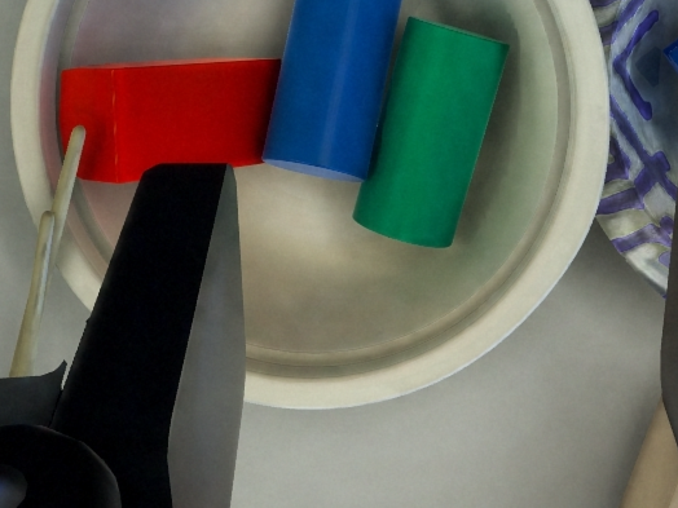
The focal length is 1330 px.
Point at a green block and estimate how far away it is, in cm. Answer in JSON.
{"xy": [435, 89], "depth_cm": 35.3}
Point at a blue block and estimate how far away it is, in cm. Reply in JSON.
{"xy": [329, 105], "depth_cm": 35.1}
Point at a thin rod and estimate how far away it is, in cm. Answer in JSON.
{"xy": [58, 199], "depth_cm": 33.6}
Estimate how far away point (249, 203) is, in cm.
39.6
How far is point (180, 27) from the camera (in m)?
0.39
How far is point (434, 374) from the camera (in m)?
0.34
